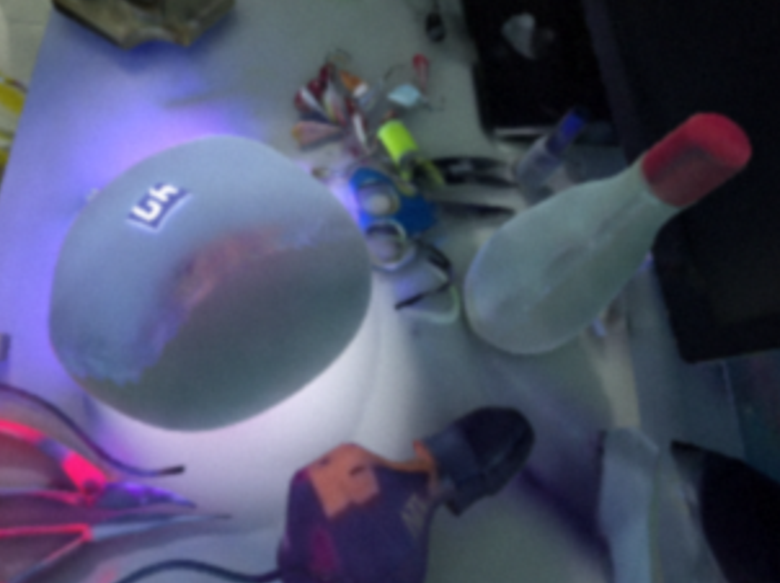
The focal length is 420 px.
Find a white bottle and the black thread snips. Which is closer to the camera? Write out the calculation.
White bottle: at (520, 308), depth ≈ 23.9 cm
Black thread snips: at (430, 176), depth ≈ 33.7 cm
Comparison: 23.9 < 33.7
Closer: white bottle
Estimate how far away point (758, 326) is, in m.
0.19
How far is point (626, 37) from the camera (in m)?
0.27
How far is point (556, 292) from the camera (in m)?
0.22
